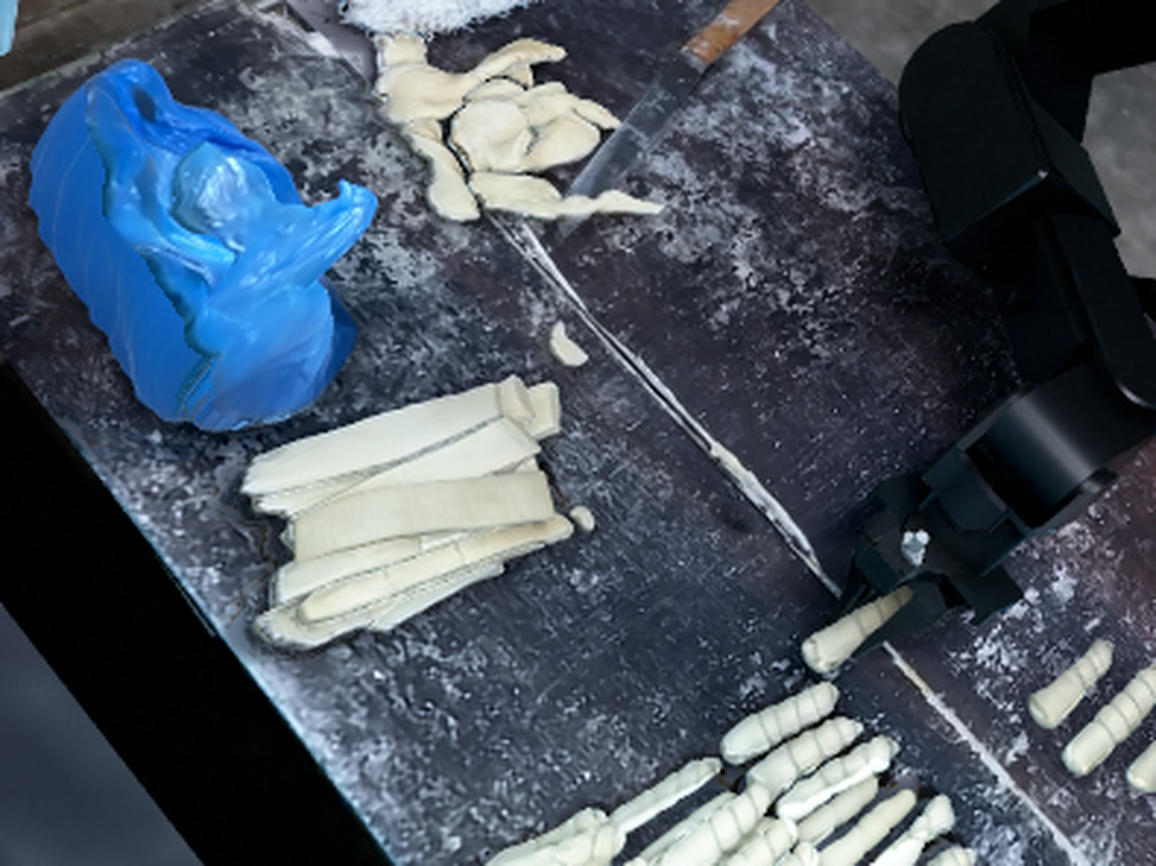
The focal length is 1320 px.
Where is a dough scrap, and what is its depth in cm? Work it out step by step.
Location: (557, 144)
Edges: (503, 174), (592, 125)
Apparent span = sqrt((592 - 503)^2 + (174 - 125)^2) = 102 px
True span: about 8.5 cm
Distance = focal length * true span / apparent span = 1320 * 8.5 / 102 = 110.0 cm
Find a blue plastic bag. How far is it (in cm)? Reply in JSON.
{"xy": [182, 261], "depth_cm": 77.0}
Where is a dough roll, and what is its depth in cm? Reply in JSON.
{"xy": [902, 855], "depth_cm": 82.7}
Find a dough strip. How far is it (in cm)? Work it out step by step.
Location: (294, 469)
Edges: (243, 484), (503, 400)
Apparent span = sqrt((503 - 243)^2 + (484 - 400)^2) = 273 px
True span: about 17.9 cm
Distance = focal length * true span / apparent span = 1320 * 17.9 / 273 = 86.5 cm
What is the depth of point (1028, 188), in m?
0.806
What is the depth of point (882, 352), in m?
1.013
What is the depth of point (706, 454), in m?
0.953
